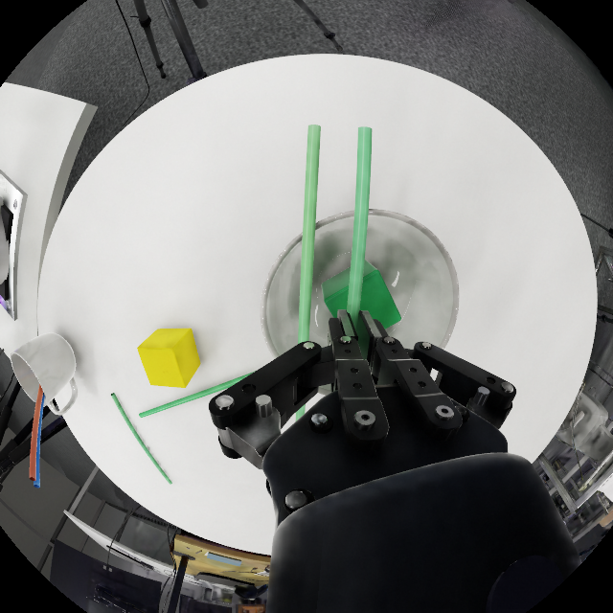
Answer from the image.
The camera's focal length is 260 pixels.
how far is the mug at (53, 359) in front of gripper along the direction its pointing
About 3.7 cm.
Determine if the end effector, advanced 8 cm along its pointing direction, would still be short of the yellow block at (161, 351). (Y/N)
N
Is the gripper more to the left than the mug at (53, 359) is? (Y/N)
N
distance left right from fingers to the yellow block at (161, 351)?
About 17.5 cm to the left.
